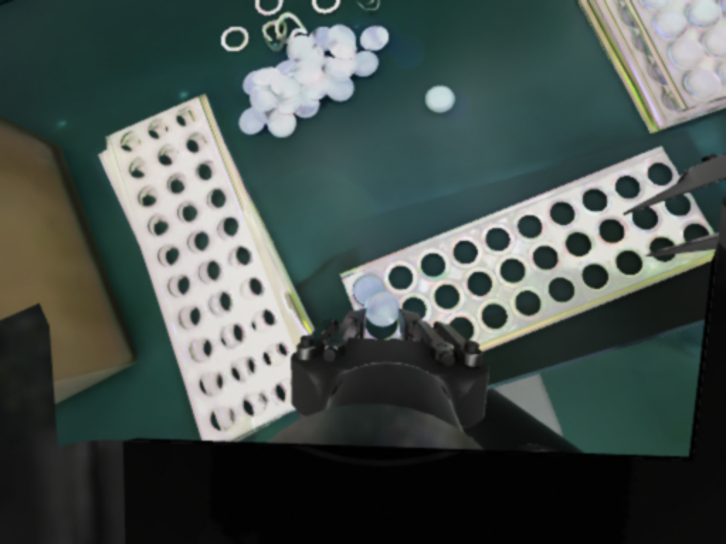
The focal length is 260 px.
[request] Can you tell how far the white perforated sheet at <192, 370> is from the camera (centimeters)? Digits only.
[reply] 26.4
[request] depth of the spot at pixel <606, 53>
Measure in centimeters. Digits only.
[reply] 29.1
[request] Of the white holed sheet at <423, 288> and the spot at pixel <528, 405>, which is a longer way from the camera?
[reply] spot at pixel <528, 405>
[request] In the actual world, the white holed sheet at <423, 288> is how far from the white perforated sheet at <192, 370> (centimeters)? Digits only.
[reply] 24.6
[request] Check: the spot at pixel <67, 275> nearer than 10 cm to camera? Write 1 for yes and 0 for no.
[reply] 0
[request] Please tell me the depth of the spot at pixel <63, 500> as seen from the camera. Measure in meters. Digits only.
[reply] 0.014
